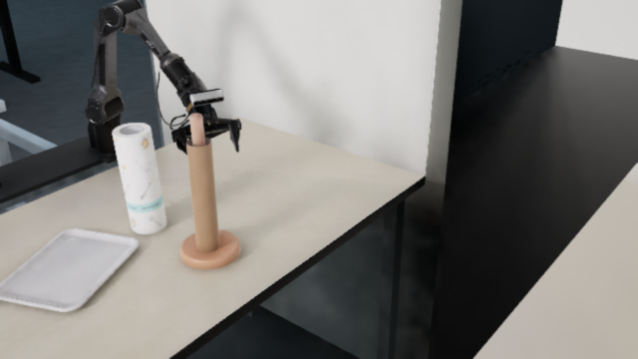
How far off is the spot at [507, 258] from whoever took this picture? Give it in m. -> 2.68m
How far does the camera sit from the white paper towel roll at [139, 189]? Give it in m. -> 1.40m
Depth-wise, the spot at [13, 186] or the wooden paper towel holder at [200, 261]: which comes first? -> the wooden paper towel holder at [200, 261]
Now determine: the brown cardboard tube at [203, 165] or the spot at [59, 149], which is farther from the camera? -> the spot at [59, 149]
